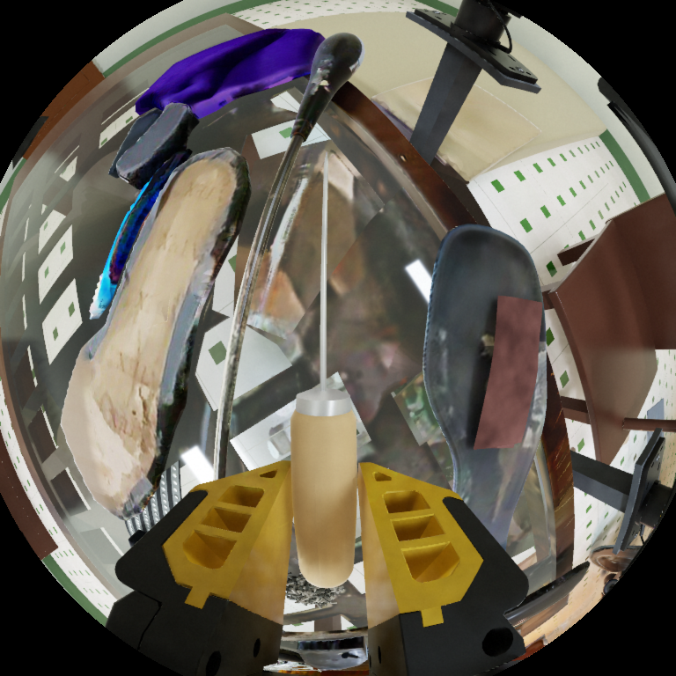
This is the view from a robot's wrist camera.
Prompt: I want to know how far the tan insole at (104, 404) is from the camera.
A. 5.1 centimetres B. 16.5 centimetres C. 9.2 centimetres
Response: C.

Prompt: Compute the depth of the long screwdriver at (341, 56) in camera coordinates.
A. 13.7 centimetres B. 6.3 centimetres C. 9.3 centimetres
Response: C.

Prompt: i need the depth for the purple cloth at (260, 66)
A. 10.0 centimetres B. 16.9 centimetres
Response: A.

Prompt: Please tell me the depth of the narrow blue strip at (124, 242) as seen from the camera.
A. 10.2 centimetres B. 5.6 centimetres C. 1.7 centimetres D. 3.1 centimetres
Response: A.

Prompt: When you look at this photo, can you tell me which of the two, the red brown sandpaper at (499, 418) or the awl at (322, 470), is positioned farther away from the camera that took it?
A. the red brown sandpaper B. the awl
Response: A.

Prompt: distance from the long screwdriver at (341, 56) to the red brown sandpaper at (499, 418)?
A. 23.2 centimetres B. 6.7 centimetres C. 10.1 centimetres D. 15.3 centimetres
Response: A.

